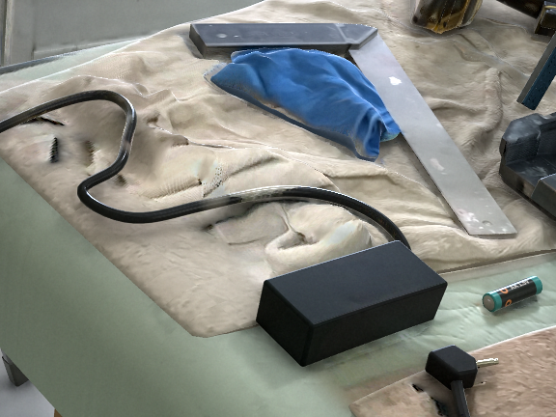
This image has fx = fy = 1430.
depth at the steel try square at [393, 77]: 1267 mm
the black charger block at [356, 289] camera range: 952 mm
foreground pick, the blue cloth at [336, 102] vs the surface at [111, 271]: The surface at [111, 271]
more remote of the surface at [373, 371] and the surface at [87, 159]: The surface at [87, 159]
